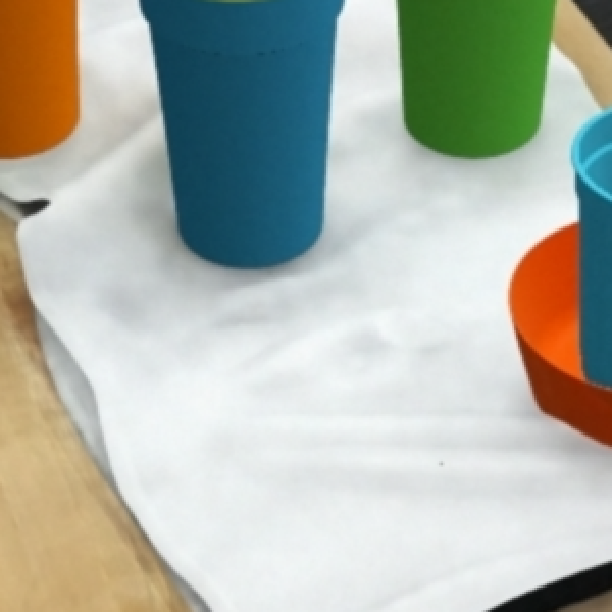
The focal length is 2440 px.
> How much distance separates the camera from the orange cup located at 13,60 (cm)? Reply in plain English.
The depth is 111.4 cm.
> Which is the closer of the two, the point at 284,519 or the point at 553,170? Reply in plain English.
Going with the point at 284,519.
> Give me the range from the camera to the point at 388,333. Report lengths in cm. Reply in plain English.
Close to 104.2 cm.
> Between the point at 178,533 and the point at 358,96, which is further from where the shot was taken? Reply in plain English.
The point at 358,96 sits farther back.
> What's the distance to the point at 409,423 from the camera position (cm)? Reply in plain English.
Roughly 99.1 cm from the viewpoint.
